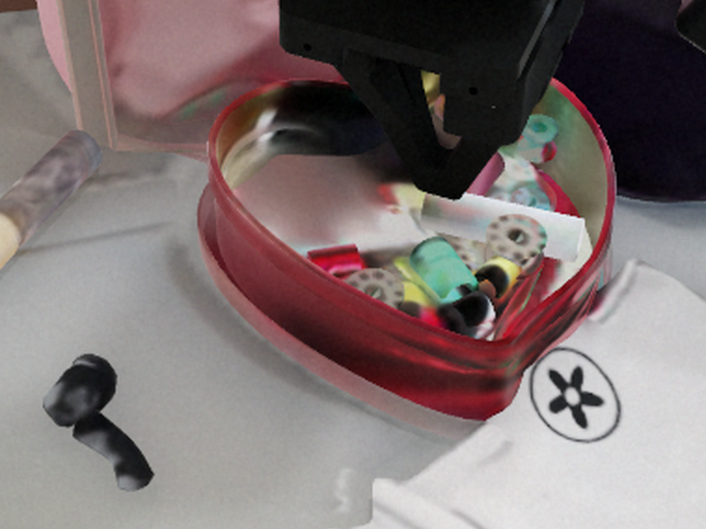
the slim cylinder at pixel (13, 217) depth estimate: 55.2 centimeters
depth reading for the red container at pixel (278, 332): 52.5 centimeters
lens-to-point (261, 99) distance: 55.3 centimeters
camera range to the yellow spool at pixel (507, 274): 51.7 centimeters
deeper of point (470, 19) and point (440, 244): Point (440, 244)
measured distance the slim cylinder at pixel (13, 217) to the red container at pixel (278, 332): 9.9 centimeters
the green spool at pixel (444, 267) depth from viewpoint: 51.2 centimeters
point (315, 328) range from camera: 51.8 centimeters
